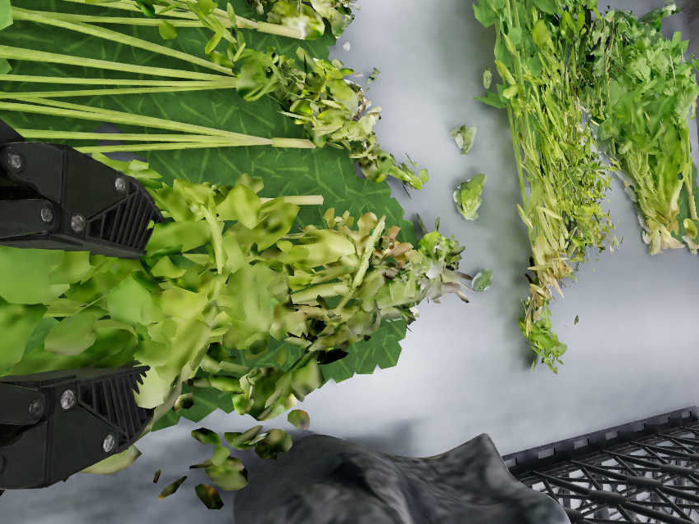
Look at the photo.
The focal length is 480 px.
From the camera's point of view, is pixel (81,436) or the black plastic lattice divider at (524,472) farther away?
black plastic lattice divider at (524,472)
Is the separation between the leaf scraps at (463,133) and the camera under 200 millimetres? (yes/no)
No.
How long would a straight line from the leaf scraps at (463,133) to the black plastic lattice divider at (524,472) be? In mm, please. Number only.
246
